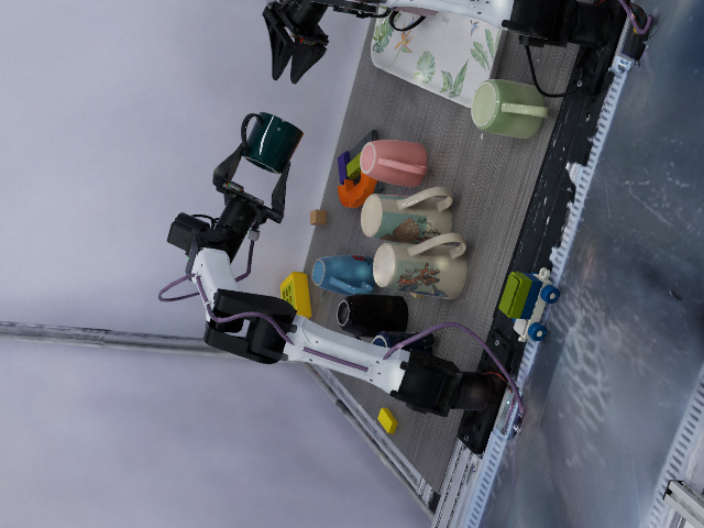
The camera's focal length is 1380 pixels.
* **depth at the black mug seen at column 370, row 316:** 2.47 m
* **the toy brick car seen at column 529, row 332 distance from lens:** 2.12 m
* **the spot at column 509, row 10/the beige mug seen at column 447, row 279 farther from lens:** the beige mug seen at column 447, row 279
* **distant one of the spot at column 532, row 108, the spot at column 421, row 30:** the spot at column 421, row 30
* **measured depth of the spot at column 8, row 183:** 2.61 m
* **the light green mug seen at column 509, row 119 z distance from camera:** 2.17 m
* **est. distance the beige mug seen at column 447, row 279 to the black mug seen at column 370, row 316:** 0.20 m
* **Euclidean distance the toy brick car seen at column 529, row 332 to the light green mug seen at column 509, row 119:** 0.34 m
